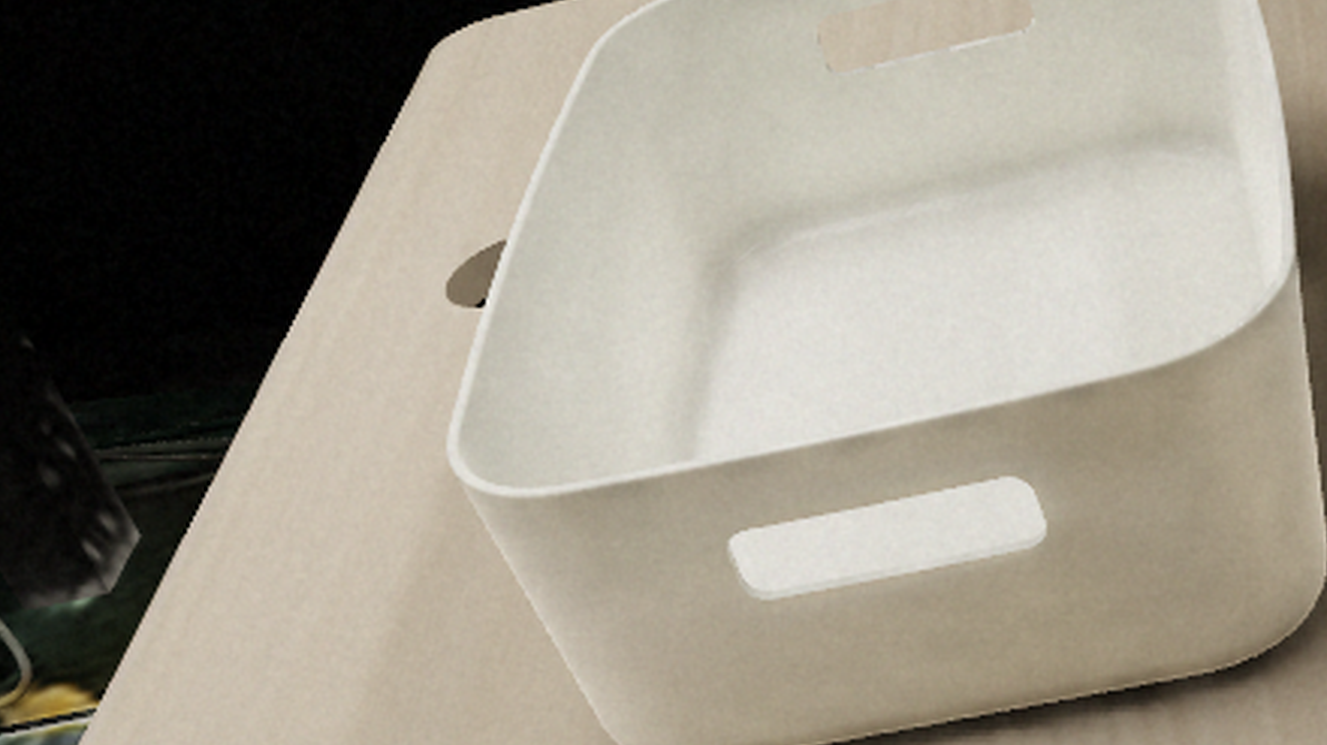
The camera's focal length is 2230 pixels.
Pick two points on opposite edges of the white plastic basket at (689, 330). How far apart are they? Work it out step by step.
Actual span ≈ 22.5 cm
Edges: (452, 412), (1296, 252)
Apparent span = √((1296 - 452)² + (412 - 252)²) = 859 px
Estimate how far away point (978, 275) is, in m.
0.70
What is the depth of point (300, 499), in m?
0.70
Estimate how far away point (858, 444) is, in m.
0.47
